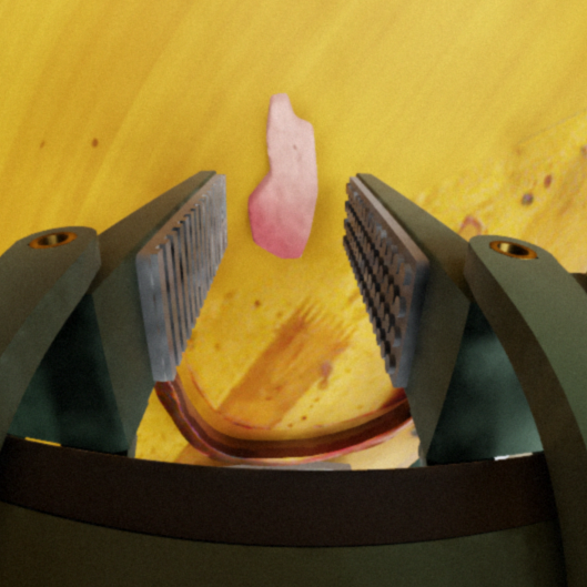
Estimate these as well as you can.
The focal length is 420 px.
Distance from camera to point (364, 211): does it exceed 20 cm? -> No.
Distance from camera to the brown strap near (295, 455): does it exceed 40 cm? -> No.
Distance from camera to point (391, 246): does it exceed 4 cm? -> Yes.
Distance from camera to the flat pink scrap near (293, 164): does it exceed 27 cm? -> No.
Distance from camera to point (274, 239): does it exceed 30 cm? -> No.
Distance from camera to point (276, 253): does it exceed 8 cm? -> Yes.
